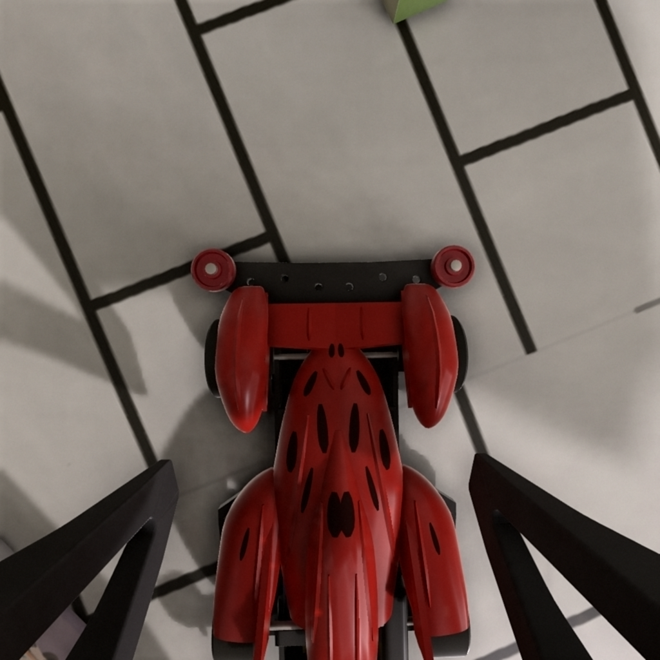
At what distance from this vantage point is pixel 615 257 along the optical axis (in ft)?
0.42

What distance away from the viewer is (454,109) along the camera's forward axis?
0.13m

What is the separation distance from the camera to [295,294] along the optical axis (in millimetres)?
119

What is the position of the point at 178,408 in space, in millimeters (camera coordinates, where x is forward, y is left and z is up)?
(126, 52, -27)

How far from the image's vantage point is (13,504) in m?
0.12

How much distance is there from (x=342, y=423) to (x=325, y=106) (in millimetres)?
106

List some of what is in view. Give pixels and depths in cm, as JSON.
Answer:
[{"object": "red toy car", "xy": [323, 470], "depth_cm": 10.1}]

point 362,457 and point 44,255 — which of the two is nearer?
point 362,457

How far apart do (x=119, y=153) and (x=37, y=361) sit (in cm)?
7.6

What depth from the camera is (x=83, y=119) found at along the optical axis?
0.409 ft

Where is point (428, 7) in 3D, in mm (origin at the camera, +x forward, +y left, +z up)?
(124, -33, 109)

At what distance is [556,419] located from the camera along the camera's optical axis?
128 mm

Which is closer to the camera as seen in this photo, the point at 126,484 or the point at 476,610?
the point at 126,484

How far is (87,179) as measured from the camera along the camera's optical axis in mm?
125

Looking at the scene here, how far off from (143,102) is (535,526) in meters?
0.17

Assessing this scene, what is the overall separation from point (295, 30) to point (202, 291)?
95 mm

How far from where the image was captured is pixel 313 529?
99 millimetres
